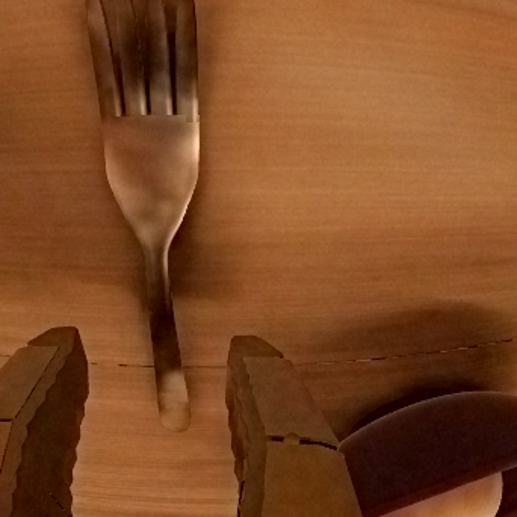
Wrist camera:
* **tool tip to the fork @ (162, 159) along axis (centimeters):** 1.9
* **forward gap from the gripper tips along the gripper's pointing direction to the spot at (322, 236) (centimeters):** 2.3
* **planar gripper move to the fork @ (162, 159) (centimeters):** right: 0.3, up: 4.9
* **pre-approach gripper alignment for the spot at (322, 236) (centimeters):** right: 4.9, up: 2.2
